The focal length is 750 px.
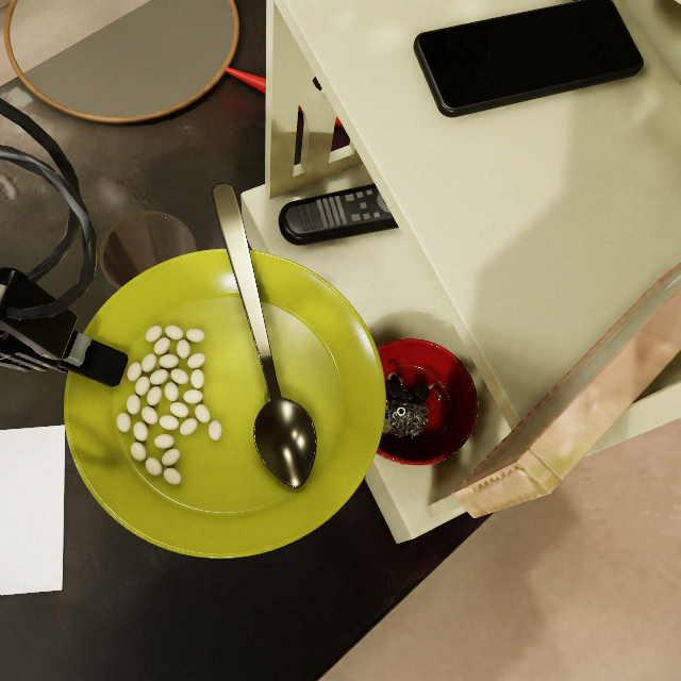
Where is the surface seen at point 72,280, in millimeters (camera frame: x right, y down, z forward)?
(-312, -70, 870)

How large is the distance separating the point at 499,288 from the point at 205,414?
0.653 feet

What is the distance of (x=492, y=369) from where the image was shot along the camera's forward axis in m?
0.454

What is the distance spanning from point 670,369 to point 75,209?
0.360 metres

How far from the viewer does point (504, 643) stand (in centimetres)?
121.8

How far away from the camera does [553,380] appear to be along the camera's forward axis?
1.494 feet

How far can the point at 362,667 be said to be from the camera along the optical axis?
1.185 m

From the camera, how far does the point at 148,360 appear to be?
460mm

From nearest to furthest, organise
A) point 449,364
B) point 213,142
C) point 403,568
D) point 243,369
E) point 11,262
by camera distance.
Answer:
point 243,369, point 449,364, point 403,568, point 11,262, point 213,142

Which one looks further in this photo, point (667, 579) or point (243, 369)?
point (667, 579)

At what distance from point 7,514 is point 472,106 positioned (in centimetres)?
62.0

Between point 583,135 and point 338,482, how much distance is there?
0.956ft

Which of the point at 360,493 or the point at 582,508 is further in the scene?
the point at 582,508

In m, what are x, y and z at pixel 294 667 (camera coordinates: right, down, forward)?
(-0.047, 0.335, 0.763)

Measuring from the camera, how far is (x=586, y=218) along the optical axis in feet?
1.620

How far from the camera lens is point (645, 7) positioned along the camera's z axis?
0.539 meters

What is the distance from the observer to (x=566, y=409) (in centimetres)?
32.5
